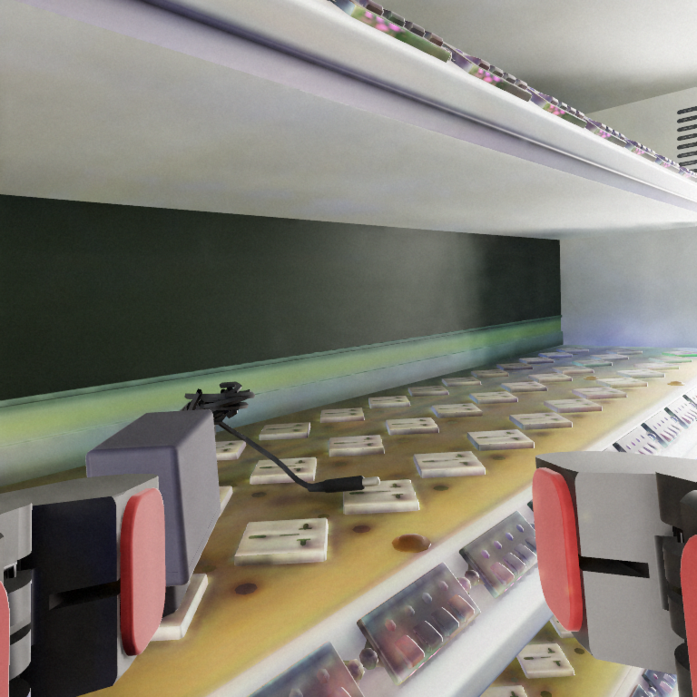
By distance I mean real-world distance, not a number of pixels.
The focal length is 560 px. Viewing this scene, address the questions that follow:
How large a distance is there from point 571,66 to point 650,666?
902 millimetres

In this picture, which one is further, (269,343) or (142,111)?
(269,343)

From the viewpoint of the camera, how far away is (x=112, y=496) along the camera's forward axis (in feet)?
0.388

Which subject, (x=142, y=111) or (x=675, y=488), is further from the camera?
(x=142, y=111)

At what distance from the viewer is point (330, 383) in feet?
2.127

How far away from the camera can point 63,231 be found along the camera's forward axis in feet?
1.421

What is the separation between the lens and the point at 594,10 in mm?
658

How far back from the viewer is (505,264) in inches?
37.66

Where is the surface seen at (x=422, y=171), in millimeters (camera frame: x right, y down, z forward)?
(52, -124, 391)

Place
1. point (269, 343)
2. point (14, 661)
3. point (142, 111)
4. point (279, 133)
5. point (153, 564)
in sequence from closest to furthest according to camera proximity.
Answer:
point (14, 661) < point (153, 564) < point (142, 111) < point (279, 133) < point (269, 343)

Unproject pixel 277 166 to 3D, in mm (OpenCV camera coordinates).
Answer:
(-45, -115, 354)

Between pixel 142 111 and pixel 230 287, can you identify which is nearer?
pixel 142 111

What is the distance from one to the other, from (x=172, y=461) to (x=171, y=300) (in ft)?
1.078

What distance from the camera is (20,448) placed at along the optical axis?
0.412 metres

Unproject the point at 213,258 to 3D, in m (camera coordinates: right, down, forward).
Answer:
(-0.128, -0.086, 0.532)

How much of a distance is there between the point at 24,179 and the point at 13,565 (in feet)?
1.060

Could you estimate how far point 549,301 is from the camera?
1.093 metres

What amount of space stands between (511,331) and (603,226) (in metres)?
0.224

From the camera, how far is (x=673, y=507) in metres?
0.096

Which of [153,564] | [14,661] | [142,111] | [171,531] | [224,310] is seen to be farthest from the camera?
[224,310]

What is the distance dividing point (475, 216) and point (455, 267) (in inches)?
7.39

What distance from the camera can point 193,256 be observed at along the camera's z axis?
517 millimetres

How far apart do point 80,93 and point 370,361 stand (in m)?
0.519
